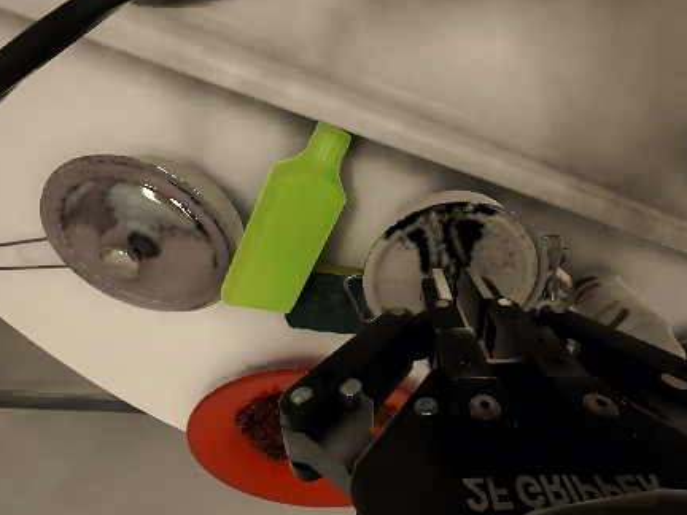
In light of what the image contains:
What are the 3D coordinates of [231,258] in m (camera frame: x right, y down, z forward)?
(-0.060, 0.000, 0.194)

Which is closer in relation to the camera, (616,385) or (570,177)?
(616,385)

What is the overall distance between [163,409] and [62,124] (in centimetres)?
26.8

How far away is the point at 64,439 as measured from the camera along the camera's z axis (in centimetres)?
62.7

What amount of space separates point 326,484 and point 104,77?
0.425 meters

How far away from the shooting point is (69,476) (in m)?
0.575

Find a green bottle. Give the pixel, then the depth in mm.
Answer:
(312, 213), 172 mm

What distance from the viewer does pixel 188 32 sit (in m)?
0.143

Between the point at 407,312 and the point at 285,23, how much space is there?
0.141 m

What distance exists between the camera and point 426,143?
138 millimetres

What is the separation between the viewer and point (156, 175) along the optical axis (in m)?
0.171

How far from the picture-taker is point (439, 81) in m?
0.145

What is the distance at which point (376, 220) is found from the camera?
0.646 feet

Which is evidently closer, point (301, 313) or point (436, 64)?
point (436, 64)

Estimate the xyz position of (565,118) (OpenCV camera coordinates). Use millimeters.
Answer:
(120, -74, 142)

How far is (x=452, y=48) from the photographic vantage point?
0.137m

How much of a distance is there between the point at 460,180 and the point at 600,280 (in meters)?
0.123

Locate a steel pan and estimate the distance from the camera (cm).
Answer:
[175, 172], 18.1 cm

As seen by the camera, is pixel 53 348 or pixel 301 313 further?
pixel 53 348
